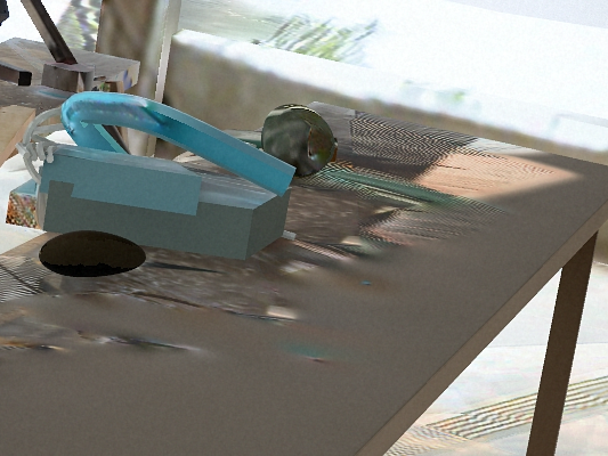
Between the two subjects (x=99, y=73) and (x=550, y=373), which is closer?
(x=550, y=373)

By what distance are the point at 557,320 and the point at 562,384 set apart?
0.12m

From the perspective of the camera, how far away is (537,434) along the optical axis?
4.40 meters

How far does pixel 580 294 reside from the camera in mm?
4332

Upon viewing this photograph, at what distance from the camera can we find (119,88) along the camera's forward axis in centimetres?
483.6

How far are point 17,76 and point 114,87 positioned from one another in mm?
508

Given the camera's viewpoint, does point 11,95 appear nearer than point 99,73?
Yes

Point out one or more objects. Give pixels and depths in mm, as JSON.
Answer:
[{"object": "bar clamp", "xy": [67, 67], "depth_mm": 4626}]

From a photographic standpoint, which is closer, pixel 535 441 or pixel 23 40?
pixel 535 441

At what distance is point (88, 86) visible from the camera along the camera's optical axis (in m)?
4.64

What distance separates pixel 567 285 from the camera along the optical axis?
4333 millimetres

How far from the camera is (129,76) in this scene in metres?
5.04

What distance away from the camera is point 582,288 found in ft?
14.20

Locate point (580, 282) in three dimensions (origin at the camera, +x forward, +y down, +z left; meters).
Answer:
(4.327, 0.098, -0.499)

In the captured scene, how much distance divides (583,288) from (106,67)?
120.9 cm

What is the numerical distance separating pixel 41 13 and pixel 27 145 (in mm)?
1480

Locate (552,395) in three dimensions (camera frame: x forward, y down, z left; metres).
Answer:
(4.382, 0.306, -0.455)

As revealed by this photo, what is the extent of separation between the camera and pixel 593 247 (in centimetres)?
430.8
